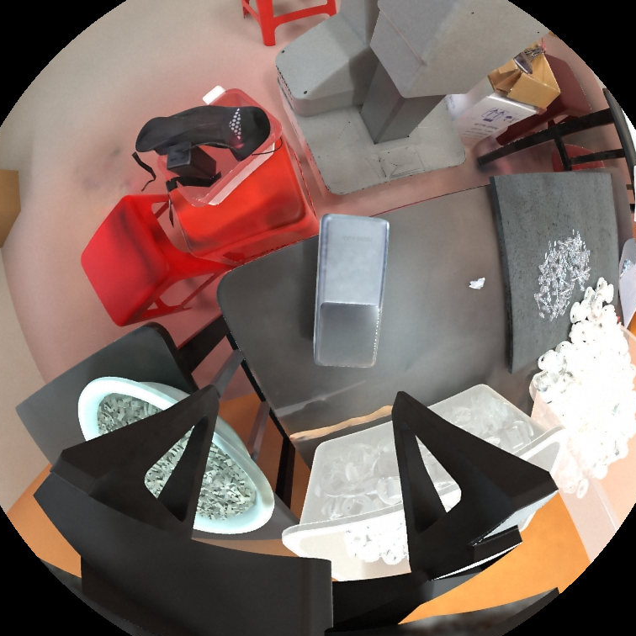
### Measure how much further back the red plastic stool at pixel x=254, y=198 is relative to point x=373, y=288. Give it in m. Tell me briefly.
Roughly 0.288 m farther from the camera.

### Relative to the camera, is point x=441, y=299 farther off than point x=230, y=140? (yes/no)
No.

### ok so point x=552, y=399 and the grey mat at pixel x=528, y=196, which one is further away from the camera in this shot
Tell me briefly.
Point x=552, y=399 is further.

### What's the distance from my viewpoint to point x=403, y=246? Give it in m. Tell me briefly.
Looks like 0.238 m.

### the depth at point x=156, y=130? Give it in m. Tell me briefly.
It's roughly 0.300 m from the lens.

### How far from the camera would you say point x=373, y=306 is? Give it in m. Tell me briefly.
Its depth is about 0.202 m.

